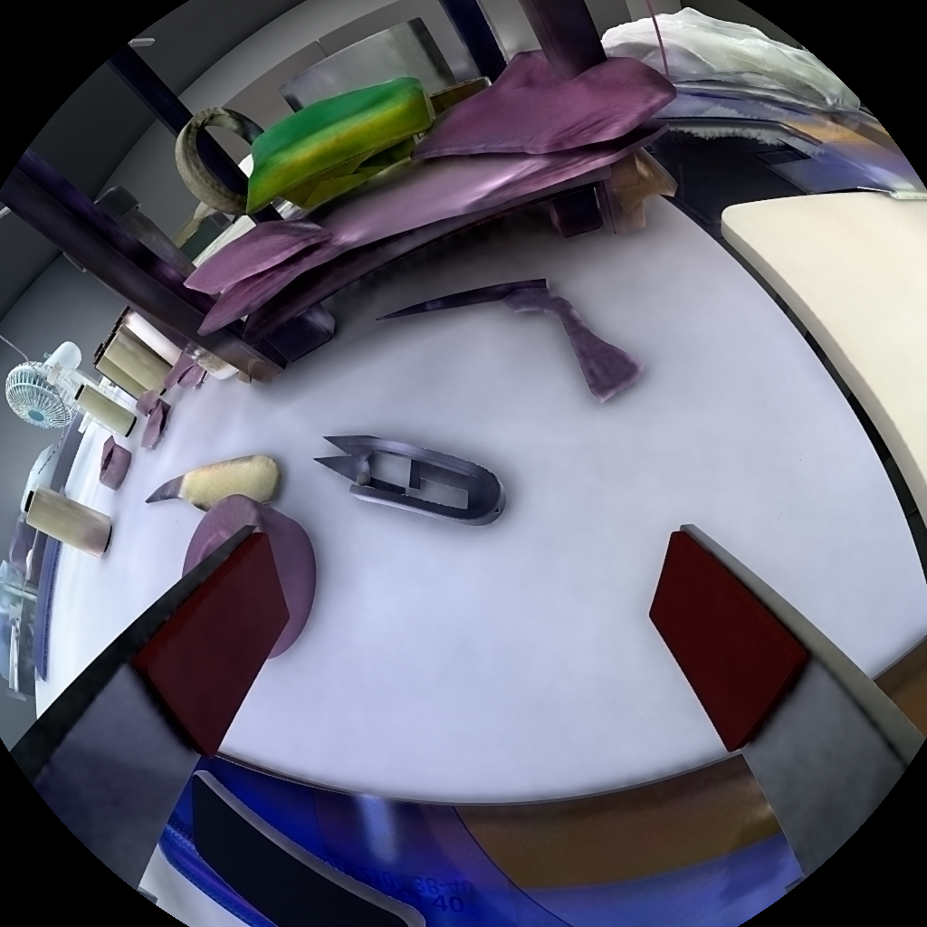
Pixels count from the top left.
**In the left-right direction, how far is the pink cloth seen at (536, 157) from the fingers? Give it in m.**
Right: 0.03 meters.

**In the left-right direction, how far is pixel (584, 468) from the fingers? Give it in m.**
Right: 0.04 meters.

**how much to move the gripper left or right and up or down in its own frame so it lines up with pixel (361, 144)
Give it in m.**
Left: 0.07 meters, then up: 0.19 meters.

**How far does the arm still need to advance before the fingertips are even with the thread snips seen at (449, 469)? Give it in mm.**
85 millimeters.

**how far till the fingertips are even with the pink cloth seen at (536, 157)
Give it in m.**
0.09 meters.

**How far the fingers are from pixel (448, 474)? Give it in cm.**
8 centimeters.

